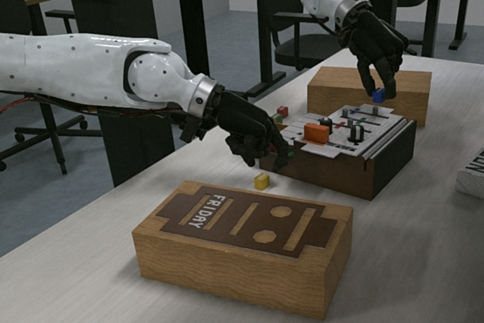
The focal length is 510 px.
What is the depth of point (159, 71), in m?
0.783
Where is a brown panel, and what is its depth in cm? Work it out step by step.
Pixel: (260, 220)
Endpoints: (162, 208), (331, 235)
Size in pixels = √((331 - 162)² + (235 - 208)²) = 171 px
Real size ≈ 24.4 cm
Distance from the camera = focal length × real size / size in pixels = 510 × 24.4 / 171 = 72.8 cm
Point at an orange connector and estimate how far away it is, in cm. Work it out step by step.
Pixel: (309, 134)
Endpoints: (304, 130), (329, 136)
Size in pixels = √((329 - 304)² + (136 - 130)²) = 26 px
Real size ≈ 4.5 cm
Distance from the camera = focal length × real size / size in pixels = 510 × 4.5 / 26 = 88.3 cm
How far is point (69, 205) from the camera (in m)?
2.332
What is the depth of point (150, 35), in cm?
106.6
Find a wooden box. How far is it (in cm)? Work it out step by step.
Pixel: (211, 275)
Endpoints: (145, 217), (345, 265)
Size in pixels = √((345 - 145)² + (265 - 217)²) = 206 px
Real size ≈ 28.2 cm
Distance from the camera = focal length × real size / size in pixels = 510 × 28.2 / 206 = 69.8 cm
